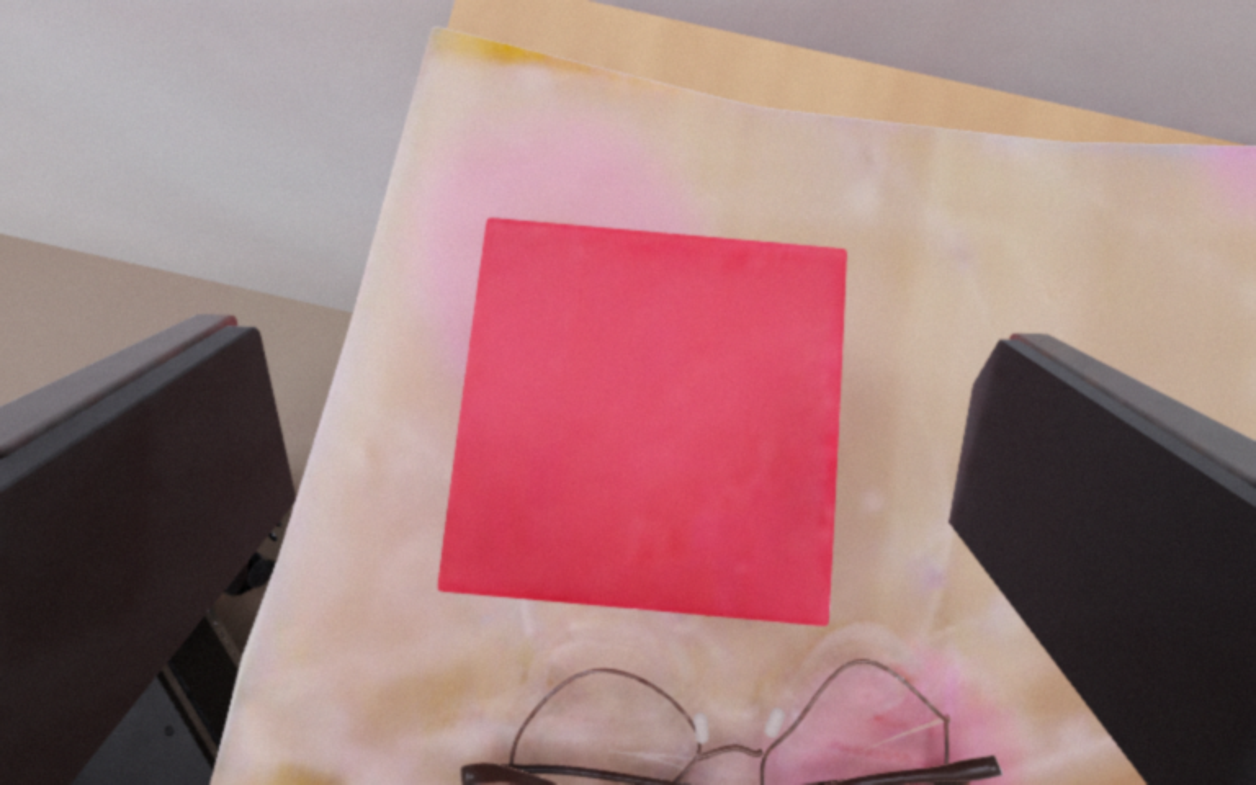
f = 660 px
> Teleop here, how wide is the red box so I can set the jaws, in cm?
6.5 cm
